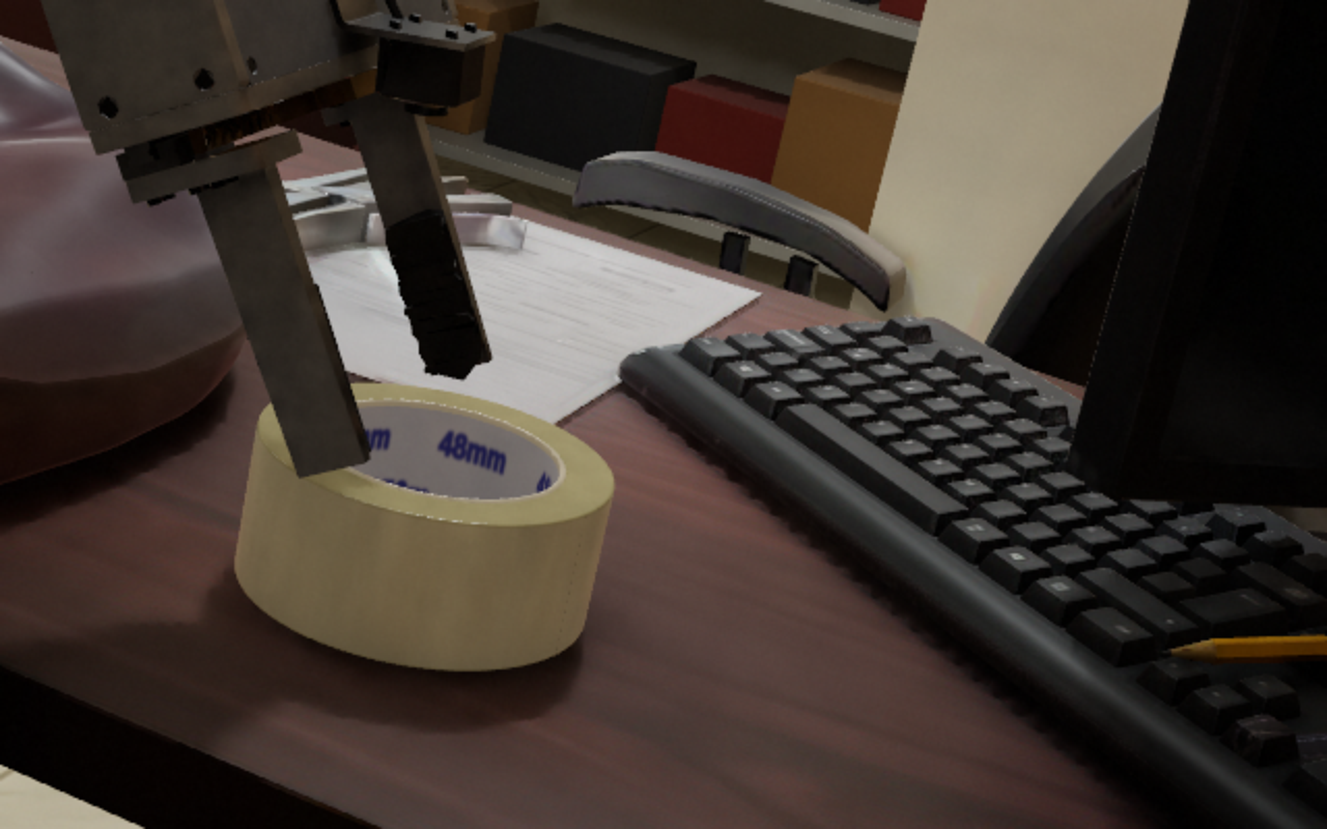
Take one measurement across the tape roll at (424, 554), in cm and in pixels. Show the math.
Actual size: about 10.7 cm
Opposite edges: (245, 498), (598, 557)
Apparent size = sqrt((598 - 245)^2 + (557 - 498)^2) = 358 px
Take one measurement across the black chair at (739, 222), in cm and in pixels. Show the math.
Actual size: about 27.0 cm
Opposite edges: (586, 162), (903, 287)
Apparent size = sqrt((903 - 586)^2 + (287 - 162)^2) = 341 px
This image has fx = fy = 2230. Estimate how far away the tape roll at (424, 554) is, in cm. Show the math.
Distance = focal length * actual size / apparent size = 2230 * 10.7 / 358 = 66.7 cm
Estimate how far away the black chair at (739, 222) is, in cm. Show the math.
Distance = focal length * actual size / apparent size = 2230 * 27.0 / 341 = 176.6 cm
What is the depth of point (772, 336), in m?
0.94
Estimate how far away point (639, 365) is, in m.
0.92
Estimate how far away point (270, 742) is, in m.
0.59
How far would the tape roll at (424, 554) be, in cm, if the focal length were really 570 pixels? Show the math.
Distance = focal length * actual size / apparent size = 570 * 10.7 / 358 = 17.0 cm
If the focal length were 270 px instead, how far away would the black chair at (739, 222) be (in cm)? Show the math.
Distance = focal length * actual size / apparent size = 270 * 27.0 / 341 = 21.4 cm
